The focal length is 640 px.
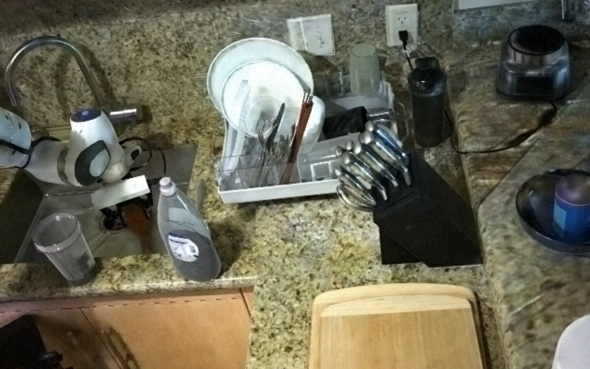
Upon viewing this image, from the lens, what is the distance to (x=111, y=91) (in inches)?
70.92

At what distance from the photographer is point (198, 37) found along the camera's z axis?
1666 mm

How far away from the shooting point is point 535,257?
1.157 m

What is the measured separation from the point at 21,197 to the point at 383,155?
112.1 cm

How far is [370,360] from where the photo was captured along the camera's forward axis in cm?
115.5

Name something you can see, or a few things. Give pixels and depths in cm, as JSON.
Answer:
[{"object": "black knife block", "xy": [424, 209], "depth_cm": 119.8}, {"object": "glass", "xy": [359, 58], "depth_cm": 156.5}, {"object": "clear plastic cup", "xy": [53, 236], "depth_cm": 141.3}, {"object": "black bottle", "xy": [421, 113], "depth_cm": 150.2}]

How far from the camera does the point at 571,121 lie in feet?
4.582

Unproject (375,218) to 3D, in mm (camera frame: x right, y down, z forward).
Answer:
(155, 64, 1227)

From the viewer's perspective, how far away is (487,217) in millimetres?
1242

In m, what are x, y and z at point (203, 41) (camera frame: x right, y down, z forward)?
(-0.240, -0.375, 1.673)

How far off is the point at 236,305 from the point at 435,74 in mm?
703

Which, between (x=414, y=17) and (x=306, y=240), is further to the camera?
(x=414, y=17)

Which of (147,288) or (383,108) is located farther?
(383,108)

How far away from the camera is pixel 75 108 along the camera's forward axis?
1.849 metres

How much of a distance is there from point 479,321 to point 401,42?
0.760 meters

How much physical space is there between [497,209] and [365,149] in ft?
0.980

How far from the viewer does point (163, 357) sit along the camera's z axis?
5.521 ft

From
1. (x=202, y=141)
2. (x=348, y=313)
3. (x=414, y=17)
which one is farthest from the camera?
(x=202, y=141)
